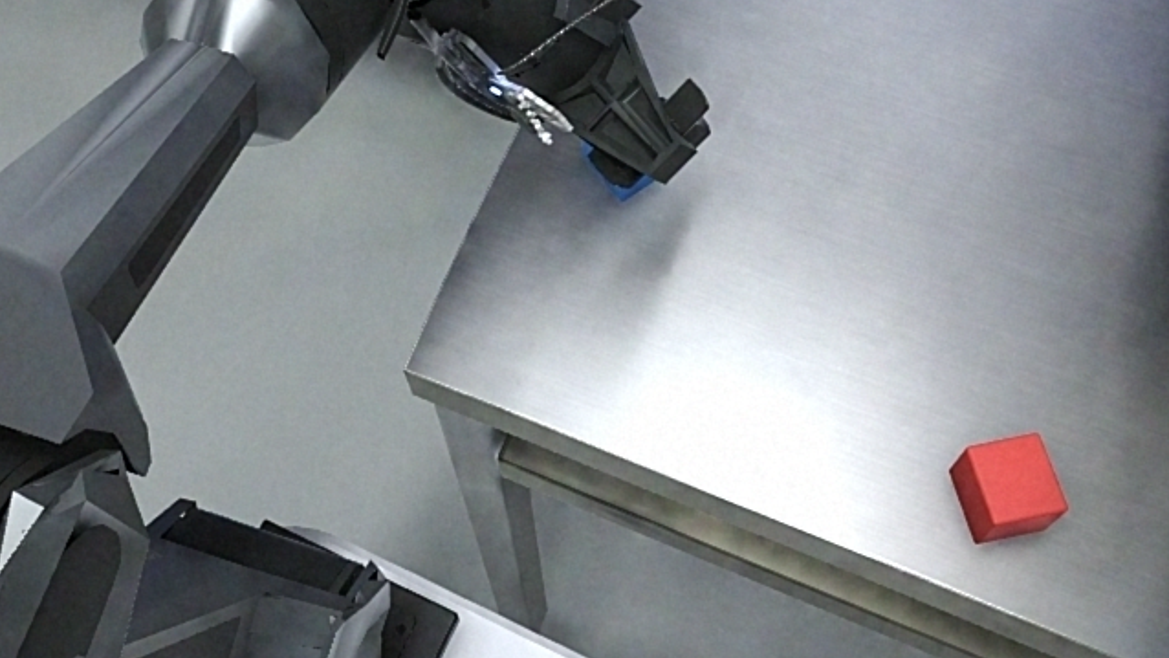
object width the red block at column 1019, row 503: 2 inches.
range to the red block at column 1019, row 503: 24 inches.
